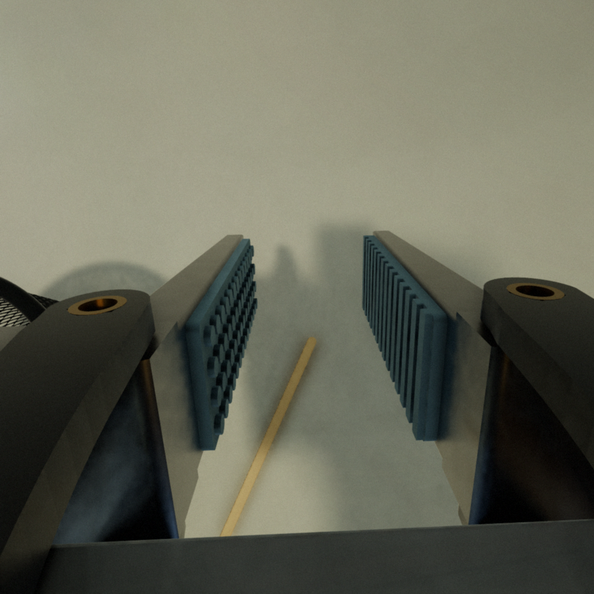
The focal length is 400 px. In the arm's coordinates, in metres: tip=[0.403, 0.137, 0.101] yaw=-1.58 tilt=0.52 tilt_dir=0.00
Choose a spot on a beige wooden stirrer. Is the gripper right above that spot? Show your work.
Beige wooden stirrer: at (257, 459)
Spot straight below the gripper: (308, 316)
Offset right in the picture: about -0.026 m
Offset up in the picture: about -0.069 m
Picture right, in the arm's axes = (cos(yaw), sin(yaw)) = (cos(-1.58), sin(-1.58)) = (-0.009, -1.000)
Picture up, in the arm's axes = (-sin(yaw), cos(yaw)) = (1.000, -0.009)
Move = offset right * picture right + offset up * picture up = -0.026 * (-0.009, -1.000) + (-0.069) * (1.000, -0.009) = (-0.069, 0.027) m
Goal = tip + move = (0.403, 0.137) + (-0.069, 0.027) = (0.334, 0.164) m
Length of the move = sqrt((-0.069)^2 + 0.027^2) = 0.074 m
Lined up (within 0.02 m)? 0.074 >= 0.02, so no
